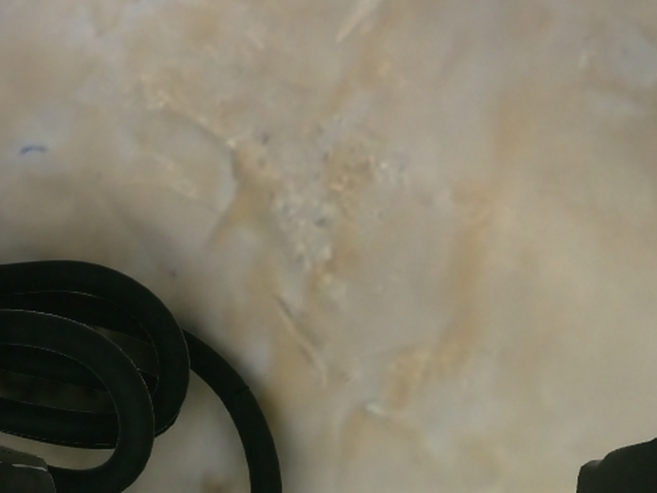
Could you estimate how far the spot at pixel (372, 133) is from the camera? The estimated depth of the spot at pixel (372, 133) from the camera is 21.9 centimetres.
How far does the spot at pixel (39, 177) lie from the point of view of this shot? Along the camera's viewing axis, the spot at pixel (39, 177) is 22.9 centimetres out.
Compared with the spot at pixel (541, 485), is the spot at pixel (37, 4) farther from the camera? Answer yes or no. yes
